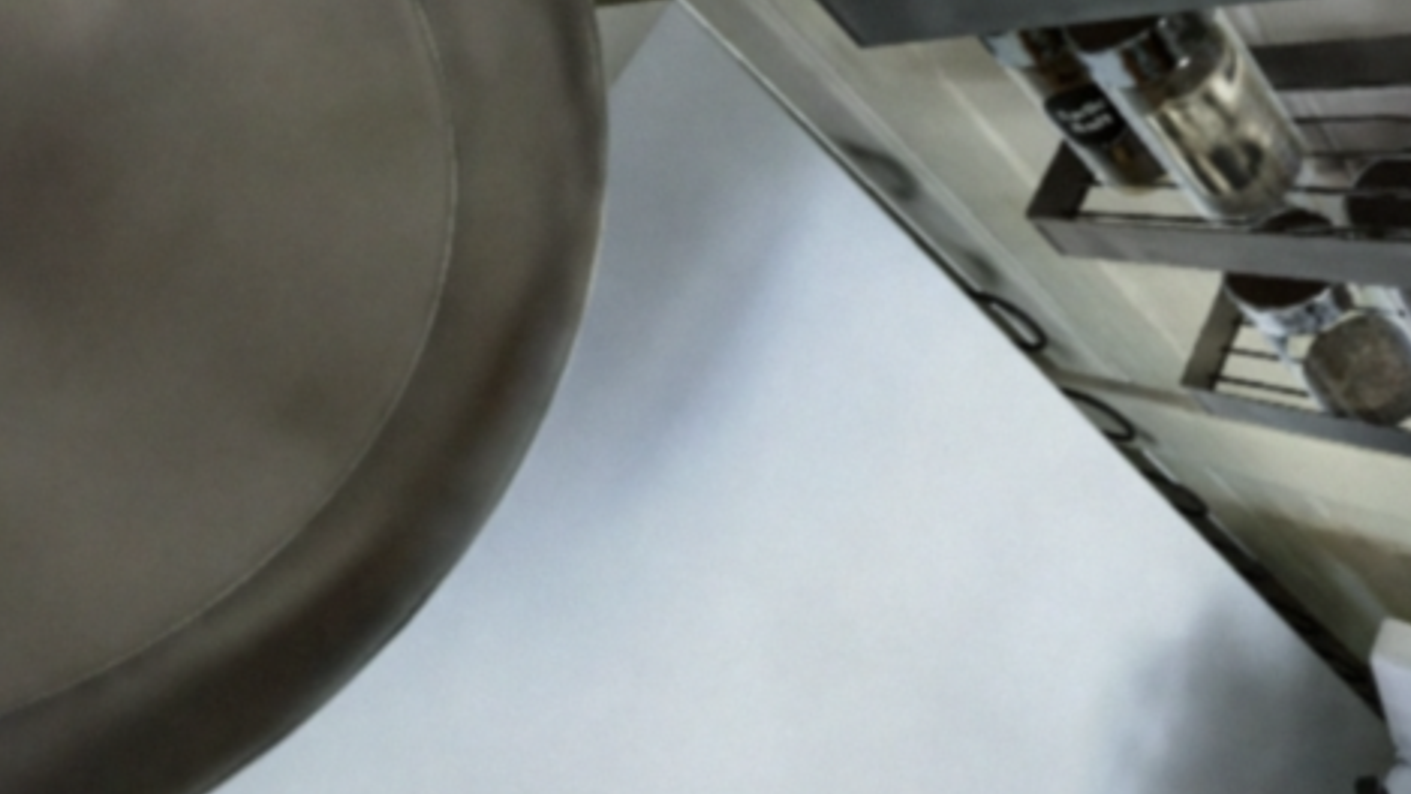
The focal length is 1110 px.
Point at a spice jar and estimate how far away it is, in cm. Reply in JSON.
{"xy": [1238, 163], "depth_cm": 34.0}
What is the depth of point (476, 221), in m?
0.203
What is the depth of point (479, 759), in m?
0.428
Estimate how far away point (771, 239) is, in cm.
49.6
